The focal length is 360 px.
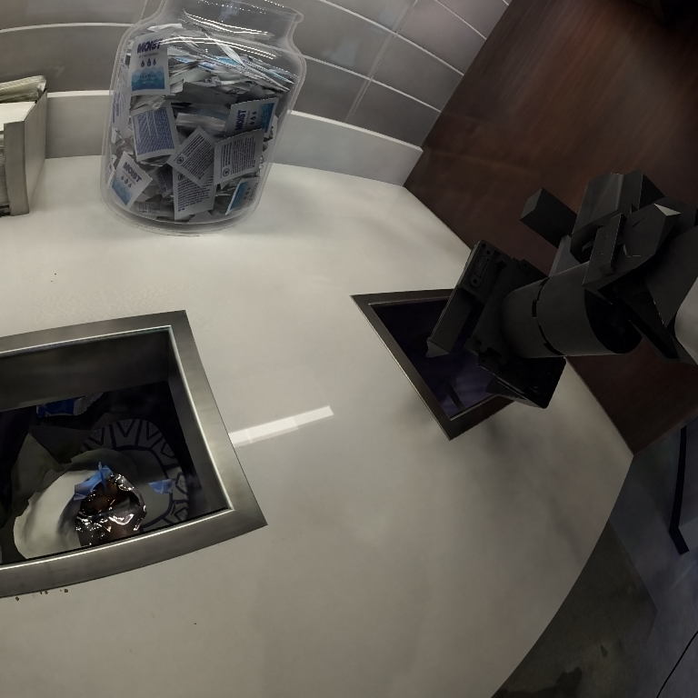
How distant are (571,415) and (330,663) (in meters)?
0.439

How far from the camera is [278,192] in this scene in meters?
0.498

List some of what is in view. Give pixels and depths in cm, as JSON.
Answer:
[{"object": "napkin holder", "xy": [20, 172], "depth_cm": 22.5}]

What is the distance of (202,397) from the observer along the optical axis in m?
0.238

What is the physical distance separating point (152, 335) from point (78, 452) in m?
0.226

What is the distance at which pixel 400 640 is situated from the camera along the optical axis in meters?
0.176

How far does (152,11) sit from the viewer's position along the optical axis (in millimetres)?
268

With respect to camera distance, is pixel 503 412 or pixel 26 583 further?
pixel 503 412

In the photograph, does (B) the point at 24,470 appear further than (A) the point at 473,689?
Yes

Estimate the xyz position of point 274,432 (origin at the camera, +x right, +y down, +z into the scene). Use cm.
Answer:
(-5.4, 5.9, 24.7)

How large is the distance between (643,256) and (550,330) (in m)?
0.096

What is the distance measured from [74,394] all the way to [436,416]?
337 mm

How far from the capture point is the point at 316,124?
0.545 meters

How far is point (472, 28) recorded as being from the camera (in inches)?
18.78

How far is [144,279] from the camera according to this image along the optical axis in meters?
0.285

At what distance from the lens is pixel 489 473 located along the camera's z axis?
302 millimetres

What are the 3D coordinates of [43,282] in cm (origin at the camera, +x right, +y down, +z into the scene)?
(-27.0, -5.9, 23.1)

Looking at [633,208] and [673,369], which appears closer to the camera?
[633,208]
